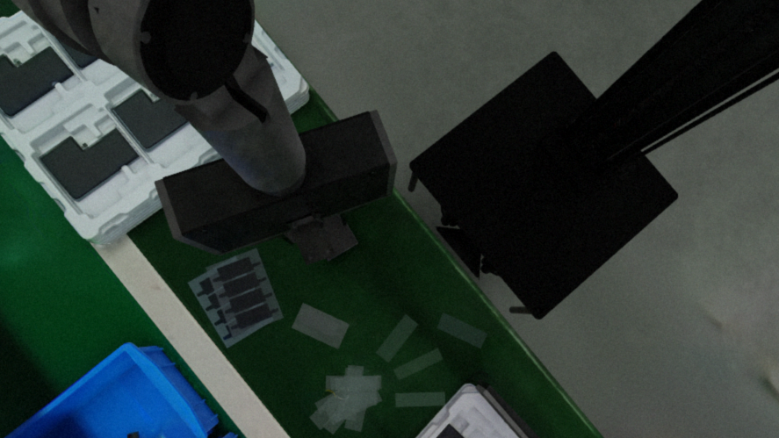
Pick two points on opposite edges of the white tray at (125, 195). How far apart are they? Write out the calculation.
True span ≈ 28.3 cm
Opposite edges: (6, 17), (155, 202)
Span in the image = sqrt((155 - 6)^2 + (202 - 17)^2) = 238 px
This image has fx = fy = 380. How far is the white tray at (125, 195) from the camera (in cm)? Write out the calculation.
Distance = focal length * true span / span in the image = 380 * 28.3 / 238 = 45.2 cm
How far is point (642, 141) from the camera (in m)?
0.753
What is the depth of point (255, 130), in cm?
16.8
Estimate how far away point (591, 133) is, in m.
0.896
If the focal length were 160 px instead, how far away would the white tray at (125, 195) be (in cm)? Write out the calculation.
Distance = focal length * true span / span in the image = 160 * 28.3 / 238 = 19.0 cm
